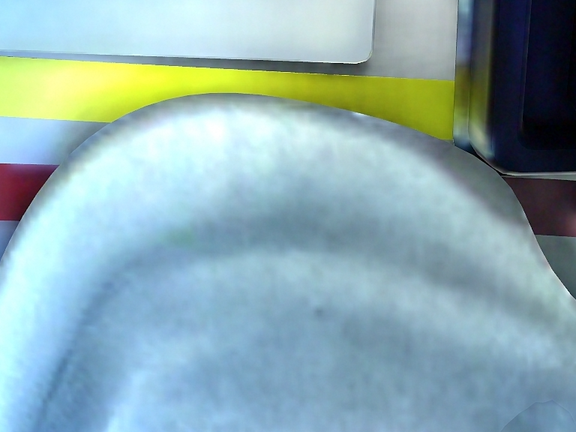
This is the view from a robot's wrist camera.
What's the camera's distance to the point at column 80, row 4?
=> 16.0 centimeters
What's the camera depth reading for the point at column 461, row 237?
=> 16.0 centimeters
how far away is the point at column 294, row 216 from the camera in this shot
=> 16.1 centimeters
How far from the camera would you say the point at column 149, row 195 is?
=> 16.8 centimeters
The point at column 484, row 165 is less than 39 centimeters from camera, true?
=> yes
